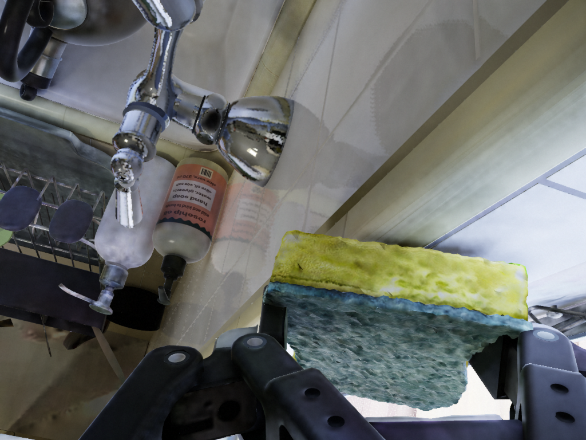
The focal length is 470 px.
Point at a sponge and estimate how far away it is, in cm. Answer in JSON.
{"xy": [369, 344], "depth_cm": 15.6}
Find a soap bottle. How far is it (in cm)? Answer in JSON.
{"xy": [198, 201], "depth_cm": 56.5}
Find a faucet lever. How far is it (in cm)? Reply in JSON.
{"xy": [127, 189], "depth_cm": 30.5}
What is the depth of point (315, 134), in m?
0.240
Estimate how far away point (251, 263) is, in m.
0.295
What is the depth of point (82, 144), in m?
0.609
